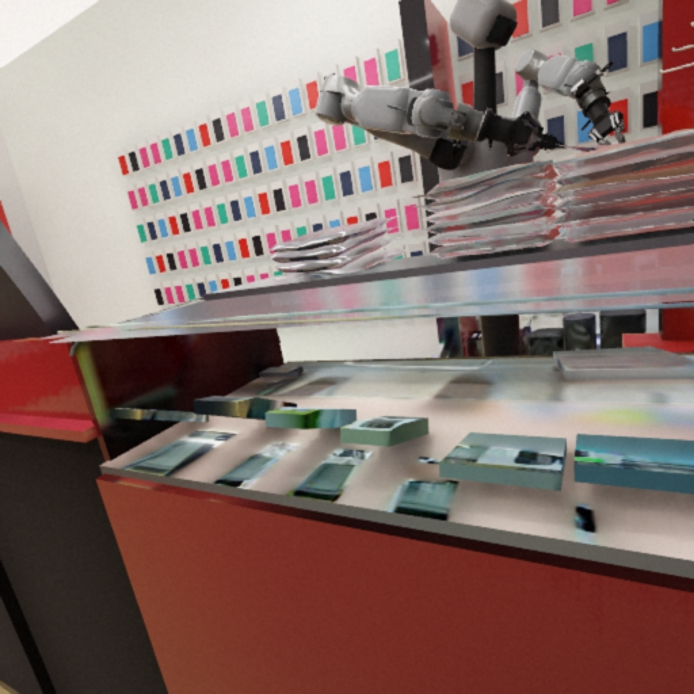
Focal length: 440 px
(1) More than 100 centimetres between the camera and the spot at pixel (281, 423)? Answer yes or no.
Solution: no
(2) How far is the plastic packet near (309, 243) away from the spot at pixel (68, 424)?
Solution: roughly 49.9 centimetres
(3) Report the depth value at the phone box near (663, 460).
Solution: The phone box near (663, 460) sits about 36.7 centimetres away.
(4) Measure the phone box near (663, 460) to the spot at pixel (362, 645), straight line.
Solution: Around 36.3 centimetres, point to point.
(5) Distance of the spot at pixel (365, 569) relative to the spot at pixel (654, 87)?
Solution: approx 281.6 centimetres
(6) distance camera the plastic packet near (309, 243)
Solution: I'd say 80.1 centimetres.
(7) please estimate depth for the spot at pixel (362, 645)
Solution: Depth: 48.5 centimetres.
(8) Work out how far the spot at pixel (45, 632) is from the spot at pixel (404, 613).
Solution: 108.0 centimetres or so.
